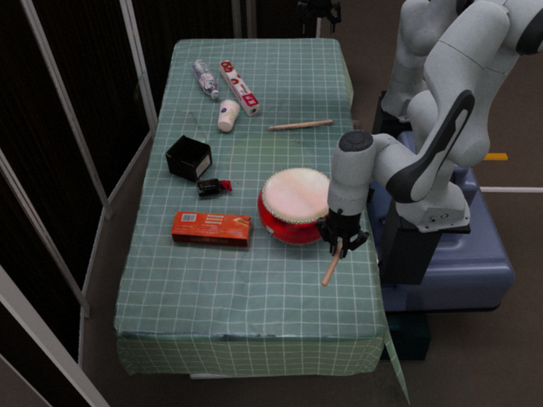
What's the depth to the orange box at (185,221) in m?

1.49 meters

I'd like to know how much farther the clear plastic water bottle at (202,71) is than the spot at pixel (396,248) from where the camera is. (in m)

0.34 meters

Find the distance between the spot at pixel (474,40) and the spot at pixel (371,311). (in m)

0.73 meters

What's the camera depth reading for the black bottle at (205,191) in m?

1.58 meters

